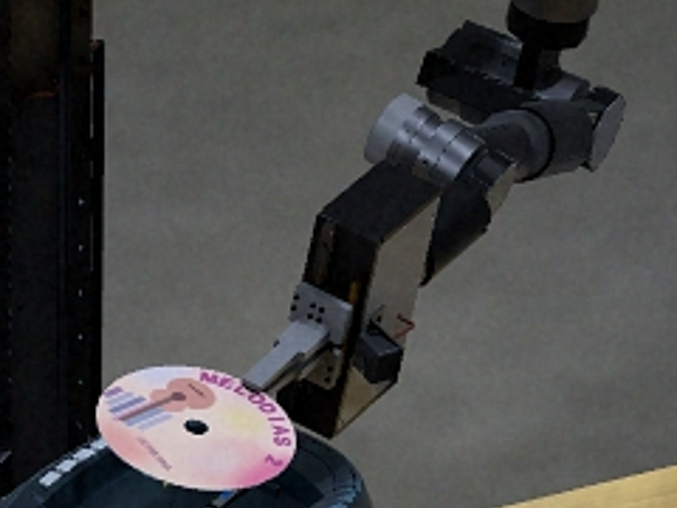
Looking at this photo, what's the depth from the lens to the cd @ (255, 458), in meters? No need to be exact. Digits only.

2.9

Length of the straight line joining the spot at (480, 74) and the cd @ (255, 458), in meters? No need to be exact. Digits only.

0.7

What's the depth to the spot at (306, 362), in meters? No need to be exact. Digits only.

3.0

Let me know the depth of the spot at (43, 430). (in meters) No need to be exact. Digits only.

3.8

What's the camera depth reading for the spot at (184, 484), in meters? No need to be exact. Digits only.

2.9

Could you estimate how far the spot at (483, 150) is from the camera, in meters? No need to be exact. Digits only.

3.2

